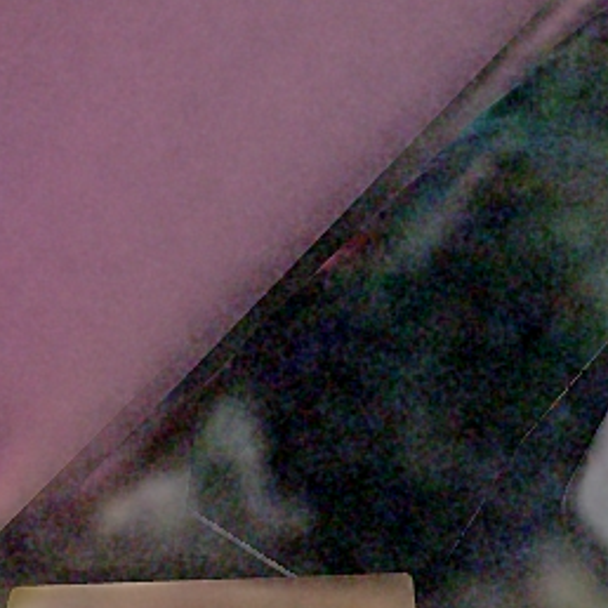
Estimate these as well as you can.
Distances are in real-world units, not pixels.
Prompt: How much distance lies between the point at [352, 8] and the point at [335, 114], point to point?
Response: ~25 mm

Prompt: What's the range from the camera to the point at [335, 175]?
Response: ~208 mm

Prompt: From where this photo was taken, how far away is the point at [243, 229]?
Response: ~182 mm

